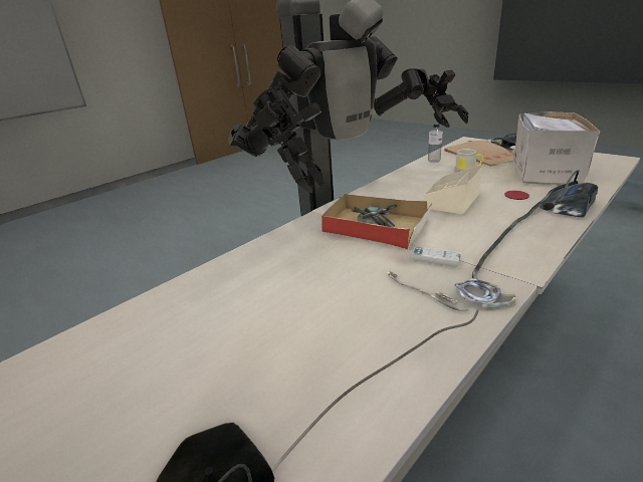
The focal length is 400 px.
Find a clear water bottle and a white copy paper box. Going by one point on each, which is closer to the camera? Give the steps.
Clear water bottle: pixel (437, 135), depth ~ 196.7 cm
White copy paper box: pixel (551, 135), depth ~ 159.0 cm
Comparison: 159.0 < 196.7
Closer: white copy paper box
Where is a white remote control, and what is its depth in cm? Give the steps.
Pixel: (419, 252)
Edges: (413, 252), (459, 259)
Size in the image = sqrt((459 - 413)**2 + (259 - 252)**2) = 47 px
True size ~ 13.8 cm
Depth = focal length * true size / size in the image = 400 * 13.8 / 47 = 117.4 cm
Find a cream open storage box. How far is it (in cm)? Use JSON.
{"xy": [452, 198], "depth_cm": 147.9}
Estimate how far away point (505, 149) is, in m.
2.105
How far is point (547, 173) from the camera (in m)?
1.658
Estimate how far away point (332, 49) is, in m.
1.345
